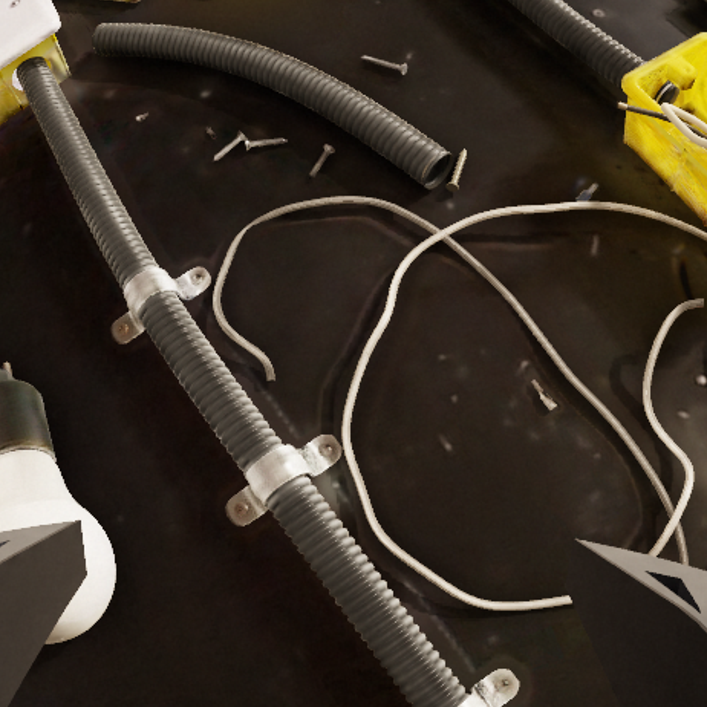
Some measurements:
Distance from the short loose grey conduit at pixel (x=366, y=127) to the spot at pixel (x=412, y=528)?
Best guess: 18.2 centimeters.
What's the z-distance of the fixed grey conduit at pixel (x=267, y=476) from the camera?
Around 25.9 centimeters.
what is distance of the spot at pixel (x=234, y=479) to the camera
It's 28.2 centimeters away.
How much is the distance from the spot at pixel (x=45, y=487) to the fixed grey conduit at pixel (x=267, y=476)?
Close to 8.8 centimeters.
